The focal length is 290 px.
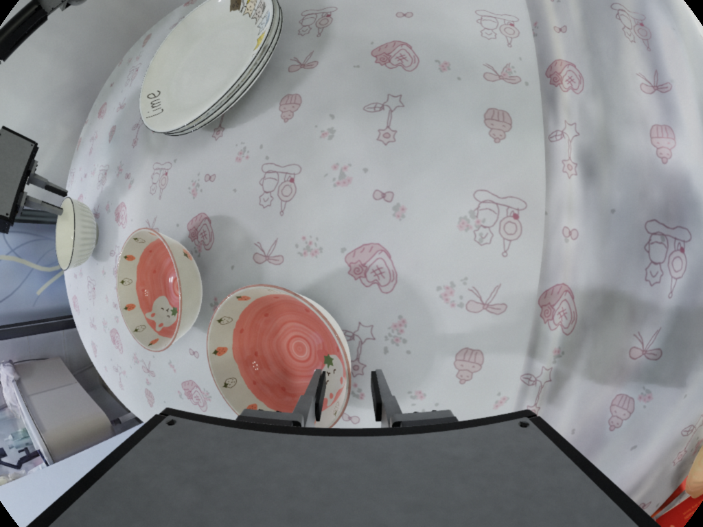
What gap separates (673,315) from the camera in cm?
10.7

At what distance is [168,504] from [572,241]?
0.265 m

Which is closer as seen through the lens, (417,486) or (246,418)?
(417,486)

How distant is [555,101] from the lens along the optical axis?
0.176 meters

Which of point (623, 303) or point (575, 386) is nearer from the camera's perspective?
point (623, 303)

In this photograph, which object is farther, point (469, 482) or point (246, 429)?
point (246, 429)

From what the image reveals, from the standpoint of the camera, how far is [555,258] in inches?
7.34

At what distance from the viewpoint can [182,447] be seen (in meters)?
0.072

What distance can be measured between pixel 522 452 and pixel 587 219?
184 millimetres

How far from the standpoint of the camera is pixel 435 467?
70mm

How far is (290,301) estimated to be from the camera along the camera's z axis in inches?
9.10

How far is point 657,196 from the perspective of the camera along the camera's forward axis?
115 mm

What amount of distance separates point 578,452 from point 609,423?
160 millimetres

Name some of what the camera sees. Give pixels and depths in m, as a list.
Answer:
- white cartoon plate [168,105]: 0.267 m
- white ribbed bowl [73,235]: 0.355 m
- pink strawberry bowl [156,309]: 0.286 m

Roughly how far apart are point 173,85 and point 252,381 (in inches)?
14.05

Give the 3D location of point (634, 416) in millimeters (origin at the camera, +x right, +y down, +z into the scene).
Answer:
(209, 113, 121)

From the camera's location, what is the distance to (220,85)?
250mm

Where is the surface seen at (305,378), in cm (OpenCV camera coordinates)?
(-4.1, 10.1, 24.2)
